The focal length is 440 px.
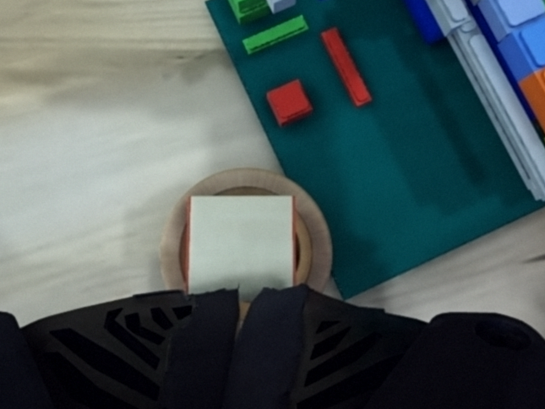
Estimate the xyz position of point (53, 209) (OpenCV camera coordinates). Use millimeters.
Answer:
(-103, 3, 206)

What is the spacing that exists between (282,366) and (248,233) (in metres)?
0.055

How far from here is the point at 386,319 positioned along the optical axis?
7.8cm

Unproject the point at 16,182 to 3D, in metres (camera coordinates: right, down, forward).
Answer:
(-0.122, -0.011, 0.207)

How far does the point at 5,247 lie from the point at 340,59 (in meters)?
0.180

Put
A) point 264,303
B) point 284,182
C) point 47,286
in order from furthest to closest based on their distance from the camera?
point 47,286
point 284,182
point 264,303

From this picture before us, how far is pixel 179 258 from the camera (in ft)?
0.485

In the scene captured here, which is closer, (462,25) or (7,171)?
(462,25)

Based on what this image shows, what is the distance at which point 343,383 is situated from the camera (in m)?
0.062

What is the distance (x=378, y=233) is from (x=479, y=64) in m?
0.082

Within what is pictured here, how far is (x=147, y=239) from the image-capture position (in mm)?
205

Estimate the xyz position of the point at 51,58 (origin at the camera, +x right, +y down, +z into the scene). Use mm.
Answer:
(-109, -72, 214)

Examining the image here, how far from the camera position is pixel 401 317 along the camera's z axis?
0.076 m

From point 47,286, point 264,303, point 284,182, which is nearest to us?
point 264,303

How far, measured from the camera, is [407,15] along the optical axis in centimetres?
21.5

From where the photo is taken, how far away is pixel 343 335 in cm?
7.9

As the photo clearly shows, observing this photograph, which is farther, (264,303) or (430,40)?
(430,40)

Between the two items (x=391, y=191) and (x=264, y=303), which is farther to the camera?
(x=391, y=191)

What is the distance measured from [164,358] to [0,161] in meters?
0.182

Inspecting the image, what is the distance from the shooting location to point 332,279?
205 mm

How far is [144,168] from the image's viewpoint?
209mm

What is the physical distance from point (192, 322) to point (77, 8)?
195mm
